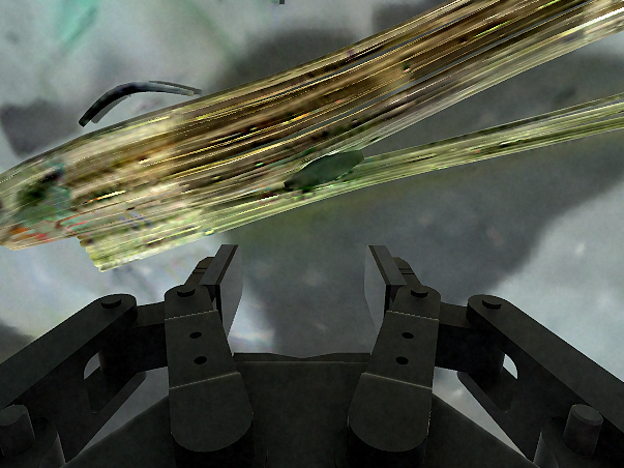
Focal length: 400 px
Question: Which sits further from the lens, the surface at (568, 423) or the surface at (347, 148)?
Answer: The surface at (347, 148)

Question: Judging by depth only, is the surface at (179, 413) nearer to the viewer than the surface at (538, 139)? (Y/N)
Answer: Y

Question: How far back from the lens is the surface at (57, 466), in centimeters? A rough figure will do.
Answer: Roughly 7 cm

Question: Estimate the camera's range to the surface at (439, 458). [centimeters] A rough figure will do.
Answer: Roughly 6 cm

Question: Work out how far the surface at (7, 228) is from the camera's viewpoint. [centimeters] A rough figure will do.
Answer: Roughly 23 cm

